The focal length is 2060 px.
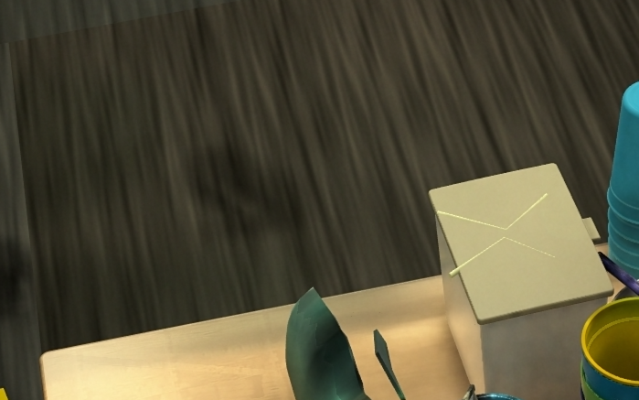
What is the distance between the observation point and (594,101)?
3615 mm

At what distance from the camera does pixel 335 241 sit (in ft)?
11.207

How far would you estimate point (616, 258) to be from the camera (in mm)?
1858

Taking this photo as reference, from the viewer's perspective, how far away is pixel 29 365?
128.80 inches

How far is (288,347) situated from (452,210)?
0.178 meters

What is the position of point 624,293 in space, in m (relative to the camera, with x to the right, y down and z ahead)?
(0.250, 0.076, 1.688)

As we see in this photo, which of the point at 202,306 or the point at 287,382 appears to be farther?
the point at 202,306

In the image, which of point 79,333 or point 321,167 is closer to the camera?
point 79,333

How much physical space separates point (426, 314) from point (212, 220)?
165.8 cm

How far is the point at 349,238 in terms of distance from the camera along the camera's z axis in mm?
3418

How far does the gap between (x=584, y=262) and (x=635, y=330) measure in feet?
0.429

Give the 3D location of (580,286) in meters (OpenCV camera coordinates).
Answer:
(0.208, 0.069, 1.644)

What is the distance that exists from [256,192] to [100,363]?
169.8 centimetres

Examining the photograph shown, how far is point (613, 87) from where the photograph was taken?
11.933 feet

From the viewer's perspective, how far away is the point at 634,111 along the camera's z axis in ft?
5.731

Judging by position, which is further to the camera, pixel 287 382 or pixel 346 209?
pixel 346 209

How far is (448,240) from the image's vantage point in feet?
5.561
